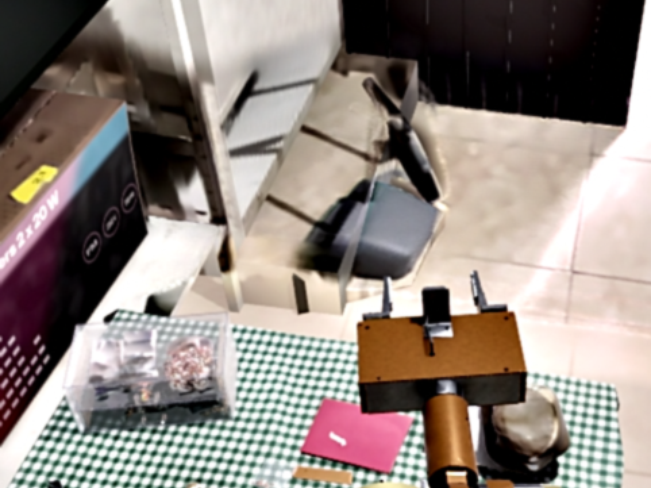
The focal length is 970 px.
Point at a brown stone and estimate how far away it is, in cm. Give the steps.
Location: (505, 437)
Endpoints: (486, 451), (563, 412)
Apparent span = √((563 - 486)² + (451 - 412)²) = 86 px
Real span ≈ 11.1 cm
Distance from the camera = focal length × real span / apparent span = 970 × 11.1 / 86 = 125.2 cm
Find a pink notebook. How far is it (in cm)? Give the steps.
Location: (361, 441)
Endpoints: (312, 424), (402, 445)
Apparent span = √((402 - 312)² + (445 - 424)²) = 92 px
Real span ≈ 12.3 cm
Distance from the camera = focal length × real span / apparent span = 970 × 12.3 / 92 = 129.7 cm
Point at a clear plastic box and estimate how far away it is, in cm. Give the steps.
Location: (97, 385)
Endpoints: (63, 380), (237, 365)
Apparent span = √((237 - 63)² + (380 - 365)²) = 175 px
Real span ≈ 21.9 cm
Distance from the camera = focal length × real span / apparent span = 970 × 21.9 / 175 = 121.4 cm
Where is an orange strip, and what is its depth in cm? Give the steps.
Location: (330, 473)
Endpoints: (293, 471), (351, 478)
Apparent span = √((351 - 293)² + (478 - 471)²) = 58 px
Real span ≈ 7.4 cm
Distance from the camera = focal length × real span / apparent span = 970 × 7.4 / 58 = 123.8 cm
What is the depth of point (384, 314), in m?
0.954
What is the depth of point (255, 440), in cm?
125.1
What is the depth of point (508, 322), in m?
0.937
